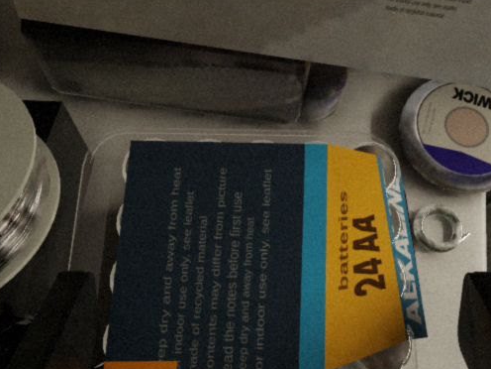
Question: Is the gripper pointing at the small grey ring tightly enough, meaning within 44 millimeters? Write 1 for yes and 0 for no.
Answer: 0

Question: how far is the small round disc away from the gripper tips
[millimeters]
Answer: approx. 83 millimeters

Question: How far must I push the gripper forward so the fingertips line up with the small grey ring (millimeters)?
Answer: approx. 42 millimeters

